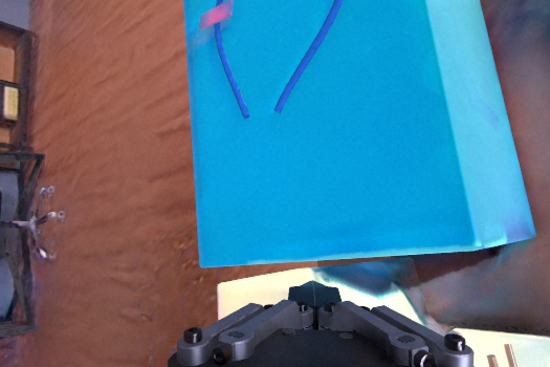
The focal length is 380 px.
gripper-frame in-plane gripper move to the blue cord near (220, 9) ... 3.0 in left, 7.8 in up
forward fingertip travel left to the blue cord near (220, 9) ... 3.8 in
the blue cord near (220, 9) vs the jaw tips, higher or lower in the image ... higher
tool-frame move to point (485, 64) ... 5.3 in right, 5.8 in up, 3.4 in forward
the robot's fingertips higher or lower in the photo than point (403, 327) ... higher
